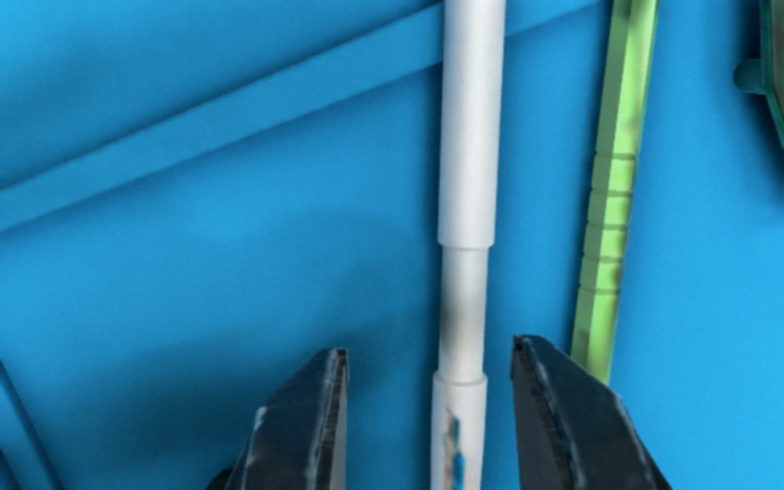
am I lined up on the craft knife at (474,136) to within 3 cm
Answer yes or no. -> Yes.
Are my finger tips less than 10 cm off from pixel (741,287)? Answer yes or no. -> Yes.
hmm, pixel (719,320)... left of my hand or right? -> Right.
Does the TCP fall short of the craft knife at (474,136) after 5.5 cm along its heading? Answer yes or no. -> No.
To grab pixel (321,183), do I steer left or right? -> Left.
Please estimate how far pixel (321,183) lies ahead of the gripper tips along its pointing axis. -> Roughly 3.0 cm.
From the tips of the fingers, how far forward along the approach axis is pixel (719,320)? -> Roughly 2.5 cm.
